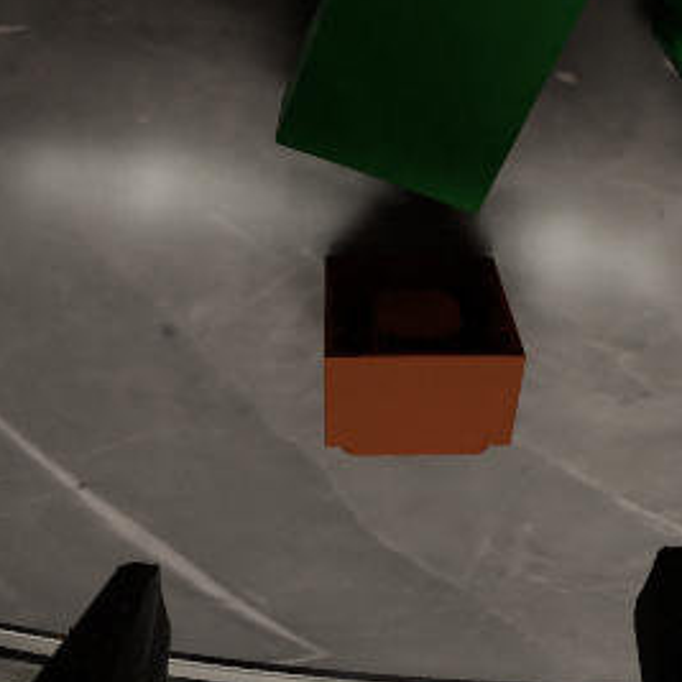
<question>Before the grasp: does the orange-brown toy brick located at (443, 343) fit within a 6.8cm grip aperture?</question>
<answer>yes</answer>
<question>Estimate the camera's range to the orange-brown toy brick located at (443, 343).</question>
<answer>about 133mm</answer>
